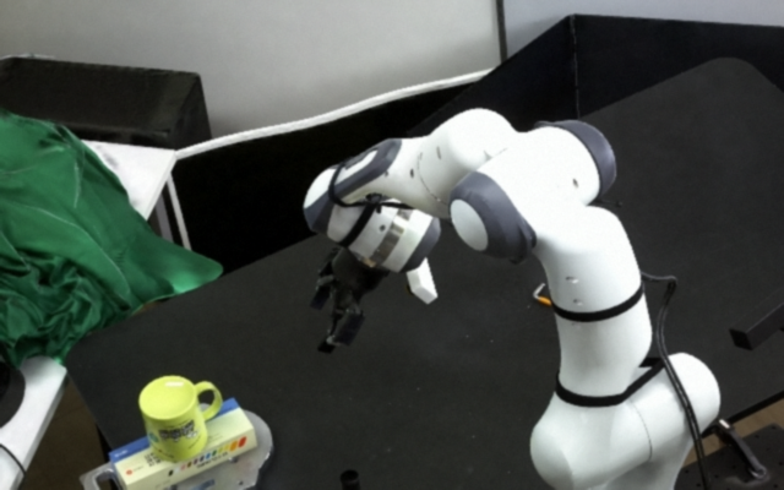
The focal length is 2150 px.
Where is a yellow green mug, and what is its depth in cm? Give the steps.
Location: (172, 415)
Opposite edges: (180, 376), (180, 461)
Size in the image = 461 - 376 = 85 px
True size ≈ 12.5 cm
Depth = focal length × true size / size in the image = 2150 × 12.5 / 85 = 316.2 cm
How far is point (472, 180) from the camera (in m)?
2.525
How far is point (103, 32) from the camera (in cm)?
445.8
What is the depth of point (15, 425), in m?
3.330
